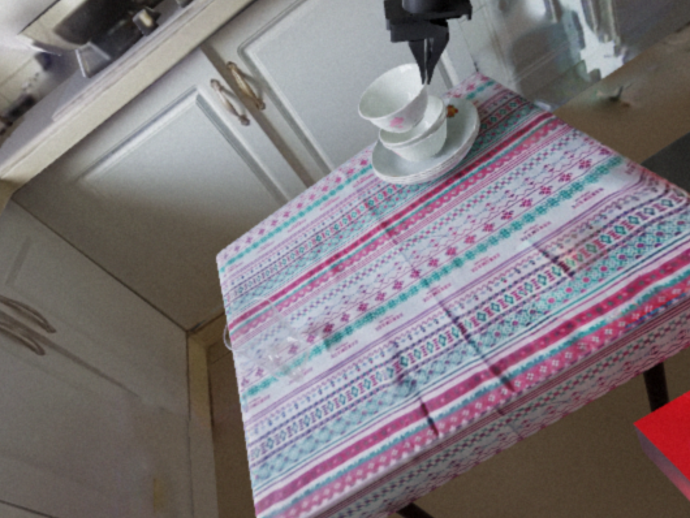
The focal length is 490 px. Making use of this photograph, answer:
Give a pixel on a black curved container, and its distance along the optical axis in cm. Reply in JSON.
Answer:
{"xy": [87, 18], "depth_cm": 111.2}

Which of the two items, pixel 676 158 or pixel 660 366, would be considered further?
pixel 676 158

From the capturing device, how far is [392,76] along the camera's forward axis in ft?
2.385

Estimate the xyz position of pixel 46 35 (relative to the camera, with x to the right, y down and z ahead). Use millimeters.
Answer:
(-677, -507, 1114)

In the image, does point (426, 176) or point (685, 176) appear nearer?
point (426, 176)

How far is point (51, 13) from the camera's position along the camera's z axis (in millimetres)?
1072

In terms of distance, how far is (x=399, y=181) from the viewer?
744 millimetres

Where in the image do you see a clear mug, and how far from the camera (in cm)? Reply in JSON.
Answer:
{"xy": [274, 354], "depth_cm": 57.7}

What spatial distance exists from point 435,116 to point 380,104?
95 mm

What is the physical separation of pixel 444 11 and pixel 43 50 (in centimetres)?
104.5

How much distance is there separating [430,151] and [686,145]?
2.018 feet

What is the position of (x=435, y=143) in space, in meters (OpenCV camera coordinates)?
(0.135, -0.172, 0.737)

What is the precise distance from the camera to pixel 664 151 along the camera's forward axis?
3.340ft

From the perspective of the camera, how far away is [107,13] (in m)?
1.137

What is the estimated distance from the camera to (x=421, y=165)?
2.532 feet

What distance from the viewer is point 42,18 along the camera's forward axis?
107.7cm

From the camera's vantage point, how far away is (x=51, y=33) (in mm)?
1108

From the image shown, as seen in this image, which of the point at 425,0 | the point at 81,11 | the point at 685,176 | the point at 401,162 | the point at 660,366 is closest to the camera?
the point at 425,0

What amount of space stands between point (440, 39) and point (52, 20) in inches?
36.77

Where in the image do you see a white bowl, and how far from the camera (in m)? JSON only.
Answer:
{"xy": [392, 93], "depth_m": 0.738}
